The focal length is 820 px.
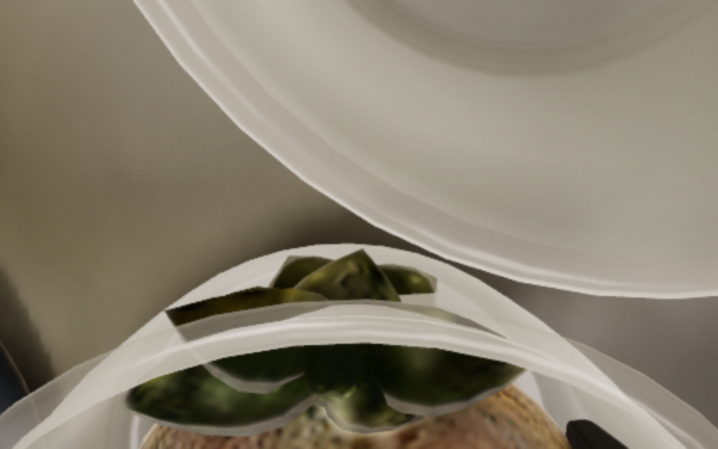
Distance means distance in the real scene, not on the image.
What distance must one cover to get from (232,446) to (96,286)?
0.049 metres

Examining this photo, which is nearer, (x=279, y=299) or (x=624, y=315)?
(x=279, y=299)

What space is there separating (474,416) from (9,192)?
0.257ft

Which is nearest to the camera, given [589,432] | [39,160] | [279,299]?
[279,299]

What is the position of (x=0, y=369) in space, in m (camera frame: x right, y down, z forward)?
(-0.053, 0.021, 0.121)

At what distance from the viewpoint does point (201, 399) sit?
8.4cm

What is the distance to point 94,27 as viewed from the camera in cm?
11.9

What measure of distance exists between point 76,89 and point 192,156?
0.064 ft

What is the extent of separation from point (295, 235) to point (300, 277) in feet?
0.136

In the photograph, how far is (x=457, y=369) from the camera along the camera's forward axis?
0.275ft

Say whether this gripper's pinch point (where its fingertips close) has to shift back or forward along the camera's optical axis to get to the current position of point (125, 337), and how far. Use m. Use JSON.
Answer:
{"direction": "forward", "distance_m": 0.021}

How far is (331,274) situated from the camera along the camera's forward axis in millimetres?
84

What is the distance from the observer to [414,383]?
85 mm

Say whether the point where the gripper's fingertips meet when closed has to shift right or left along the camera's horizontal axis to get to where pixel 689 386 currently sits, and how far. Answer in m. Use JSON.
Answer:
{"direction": "right", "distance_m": 0.057}

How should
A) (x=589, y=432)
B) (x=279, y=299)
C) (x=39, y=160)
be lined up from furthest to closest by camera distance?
1. (x=39, y=160)
2. (x=589, y=432)
3. (x=279, y=299)

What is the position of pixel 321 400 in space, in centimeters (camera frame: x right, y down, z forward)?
(-0.4, 1.9, 8.9)

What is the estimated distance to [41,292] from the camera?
0.428 ft

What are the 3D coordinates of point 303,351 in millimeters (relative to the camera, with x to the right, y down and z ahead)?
(-6, 13, 84)

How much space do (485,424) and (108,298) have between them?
0.067 meters

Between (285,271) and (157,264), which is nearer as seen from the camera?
(285,271)

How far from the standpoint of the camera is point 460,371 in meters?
0.084

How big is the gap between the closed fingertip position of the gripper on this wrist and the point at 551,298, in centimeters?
4.5

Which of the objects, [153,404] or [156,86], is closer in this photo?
[153,404]

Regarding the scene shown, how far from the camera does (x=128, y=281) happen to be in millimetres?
130

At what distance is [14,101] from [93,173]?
15mm

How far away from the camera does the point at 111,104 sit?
122mm

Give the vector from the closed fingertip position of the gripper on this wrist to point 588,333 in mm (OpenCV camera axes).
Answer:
(39, -16, 24)
